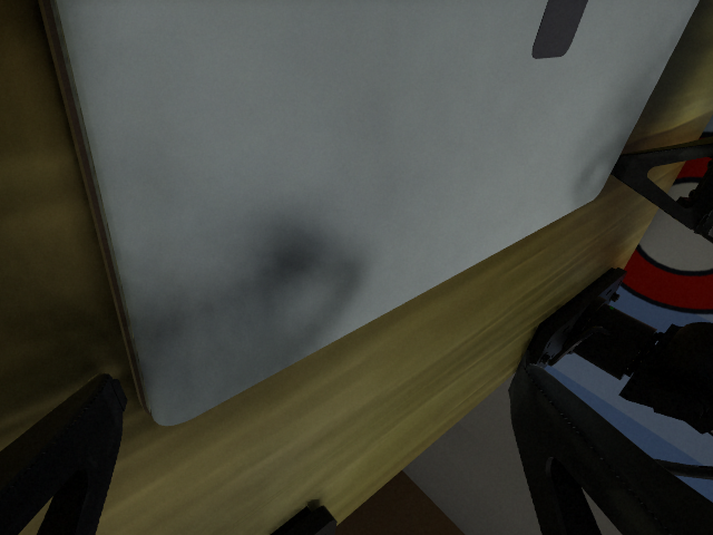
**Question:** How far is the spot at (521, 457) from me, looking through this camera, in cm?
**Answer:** ~10.1 cm

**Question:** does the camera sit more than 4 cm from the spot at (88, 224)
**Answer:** yes

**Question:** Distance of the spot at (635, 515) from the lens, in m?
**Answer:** ~0.067 m

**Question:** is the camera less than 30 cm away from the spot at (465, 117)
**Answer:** yes

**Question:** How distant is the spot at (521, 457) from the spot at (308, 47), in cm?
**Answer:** ~10.1 cm

